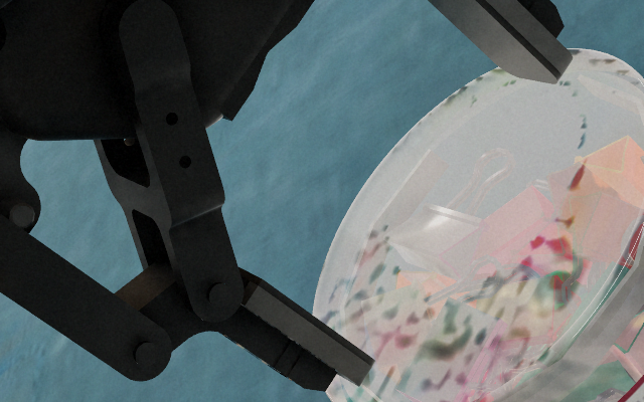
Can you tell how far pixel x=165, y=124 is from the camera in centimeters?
28.9 cm
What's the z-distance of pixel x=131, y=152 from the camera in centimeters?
31.7 cm
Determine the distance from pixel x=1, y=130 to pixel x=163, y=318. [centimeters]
5.1 cm
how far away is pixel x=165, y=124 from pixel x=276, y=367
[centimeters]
6.4 cm
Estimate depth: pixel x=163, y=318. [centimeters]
30.7 cm
